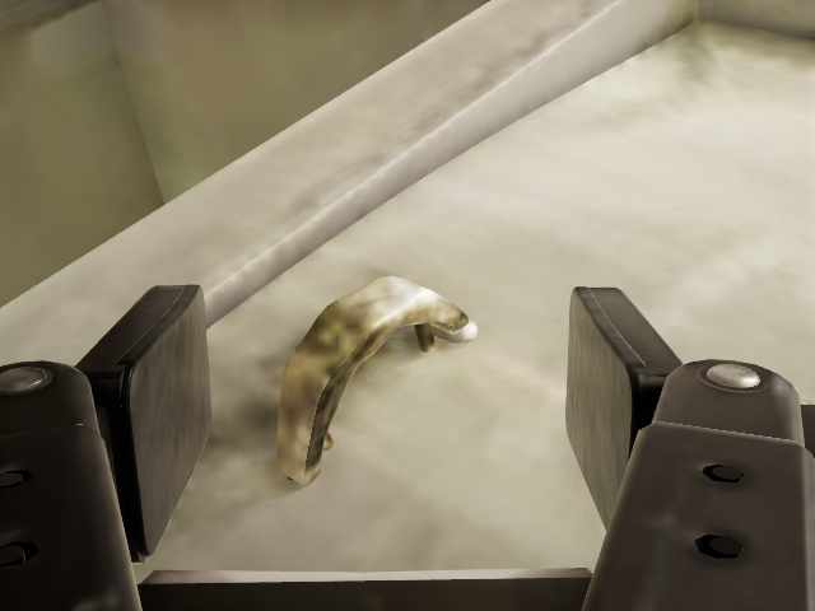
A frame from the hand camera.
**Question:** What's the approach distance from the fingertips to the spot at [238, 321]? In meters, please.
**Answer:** about 0.05 m

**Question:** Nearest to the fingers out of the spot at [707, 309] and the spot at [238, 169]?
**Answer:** the spot at [707, 309]

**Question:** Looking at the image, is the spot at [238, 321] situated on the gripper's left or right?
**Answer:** left

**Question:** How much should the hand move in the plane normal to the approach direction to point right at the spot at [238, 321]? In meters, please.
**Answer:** left: 0.03 m and down: 0.01 m

